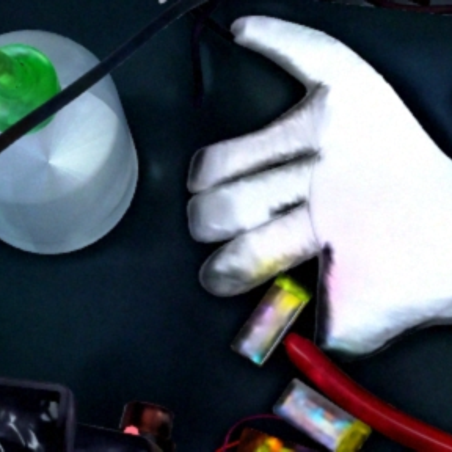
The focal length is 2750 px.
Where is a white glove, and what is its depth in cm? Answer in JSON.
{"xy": [366, 170], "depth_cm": 104.4}
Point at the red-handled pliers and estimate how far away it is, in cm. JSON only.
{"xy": [413, 433], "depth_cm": 101.5}
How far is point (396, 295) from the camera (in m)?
1.03
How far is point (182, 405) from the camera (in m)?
1.03
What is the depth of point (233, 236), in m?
1.04
